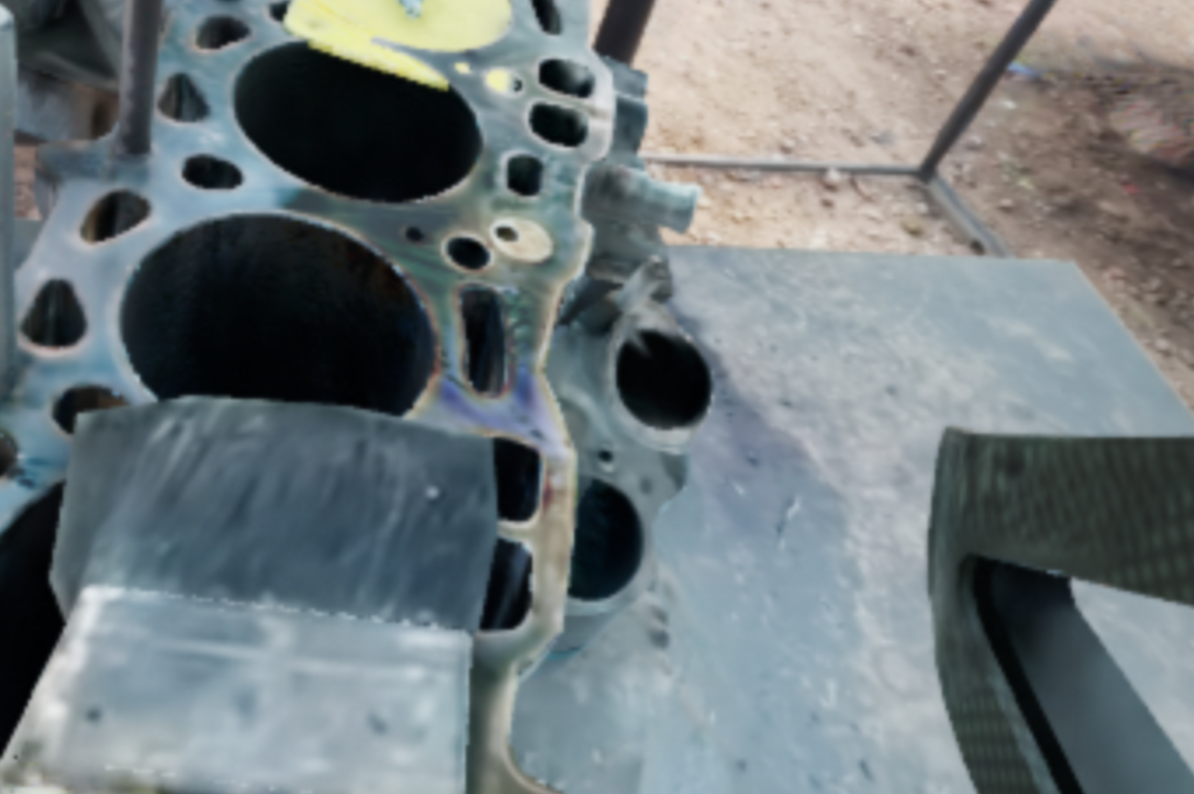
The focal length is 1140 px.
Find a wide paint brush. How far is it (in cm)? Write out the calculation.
Position in the image: (260, 704)
Opposite edges: (56, 650), (468, 692)
Apparent span = √((468 - 56)² + (692 - 650)²) = 414 px
Actual span ≈ 7.1 cm
Depth = focal length · actual span / apparent span = 1140 · 7.1 / 414 = 19.6 cm
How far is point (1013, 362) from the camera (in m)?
0.76
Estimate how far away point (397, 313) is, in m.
0.30
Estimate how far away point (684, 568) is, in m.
0.56
